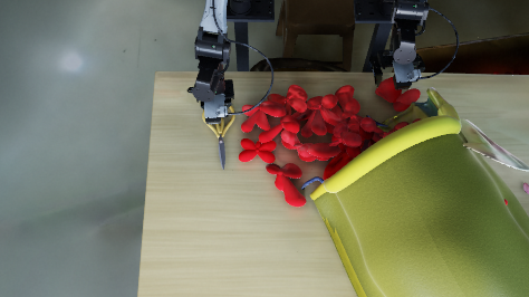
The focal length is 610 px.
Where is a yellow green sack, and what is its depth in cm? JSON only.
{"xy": [406, 227], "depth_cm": 139.3}
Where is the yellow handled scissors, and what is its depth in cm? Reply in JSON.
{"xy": [221, 154], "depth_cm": 170.7}
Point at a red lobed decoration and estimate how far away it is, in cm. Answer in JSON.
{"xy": [294, 142], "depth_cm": 169.0}
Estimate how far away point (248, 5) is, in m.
1.854
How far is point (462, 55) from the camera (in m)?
2.292
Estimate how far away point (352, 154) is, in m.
1.630
